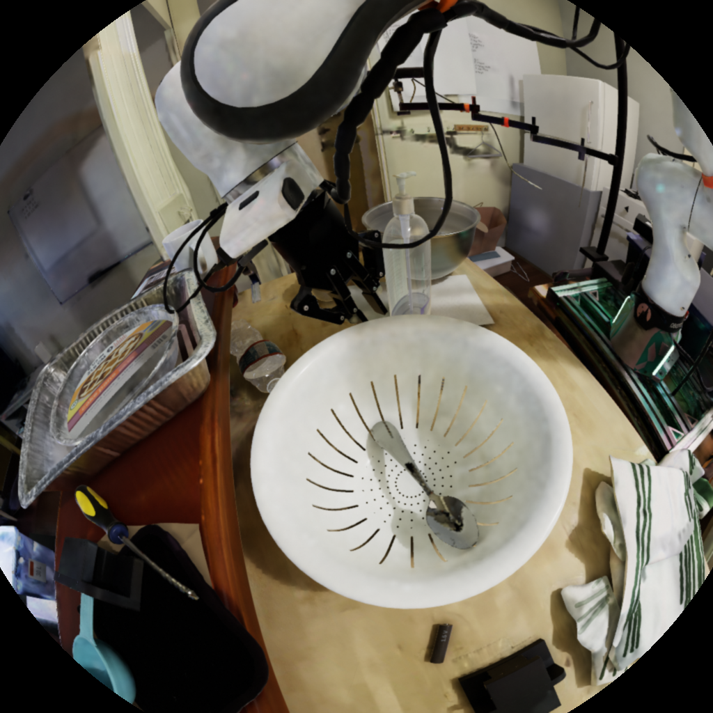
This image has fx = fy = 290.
The distance from the camera to the white striped towel at x=649, y=493 is 0.183 m.
The distance from the camera to the foil tray at x=165, y=401 is 0.228 m.
The distance from the camera to the surface at x=384, y=436 is 0.329 m.
The distance from the camera to the surface at x=331, y=63 is 0.076 m.
The distance from the camera to the white plastic colander at x=408, y=338 is 0.295 m.
The distance from the camera to the surface at x=372, y=528 is 0.275 m.
